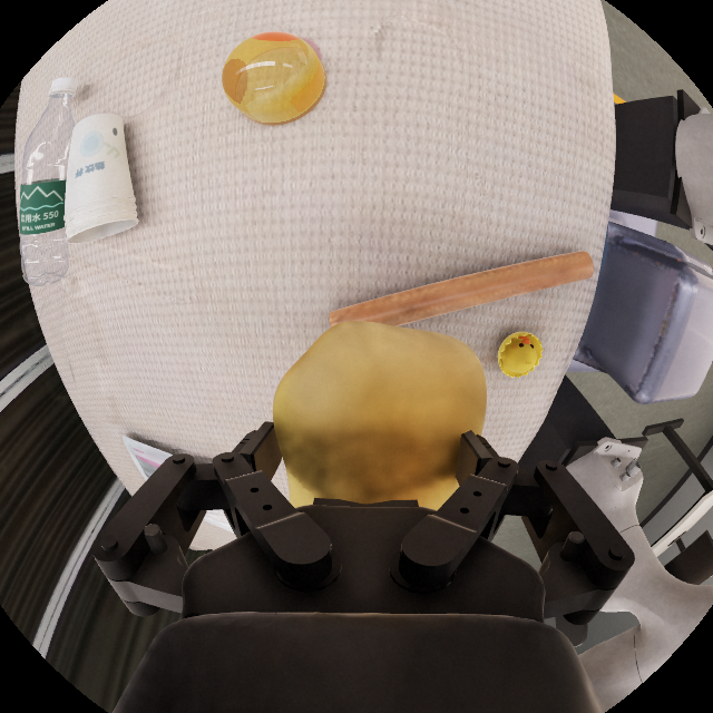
the brown wooden stick at [423, 296] camera distance:
22 centimetres.
measured depth of the white paper cup at [94, 148]:
13 centimetres.
the translucent yellow dome toy at [291, 64] distance from viewpoint:
12 centimetres.
camera range to the small yellow toy bird at [520, 362]:
24 centimetres.
nearest pick (point [439, 312], point [494, 505]):
Point [494, 505].
sensor-to-point [324, 401] distance:
11 centimetres.
real distance the small yellow toy bird at [520, 362] to the white paper cup at [94, 148]:
41 centimetres.
